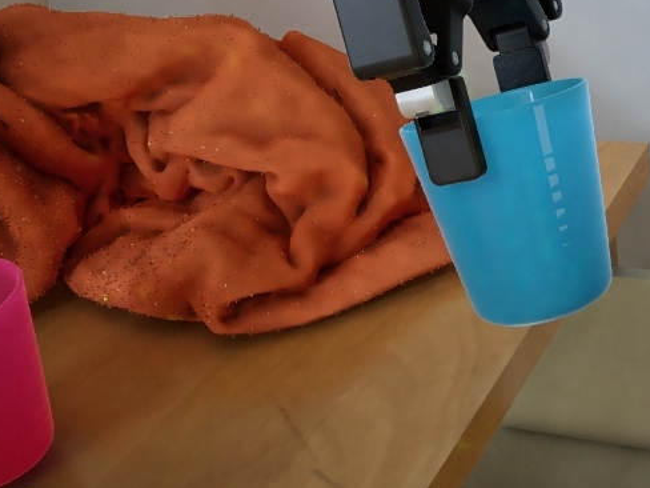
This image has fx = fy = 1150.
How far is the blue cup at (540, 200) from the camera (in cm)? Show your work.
Physical size ≈ 6.5 cm
Edge pixels: (441, 234), (600, 181)
Size in pixels = sqrt((600 - 441)^2 + (234 - 181)^2) = 168 px
Depth = focal length * physical size / size in pixels = 1150 * 6.5 / 168 = 44.5 cm
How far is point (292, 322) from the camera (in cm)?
58.8
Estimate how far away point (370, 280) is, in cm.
60.1
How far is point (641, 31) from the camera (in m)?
0.753
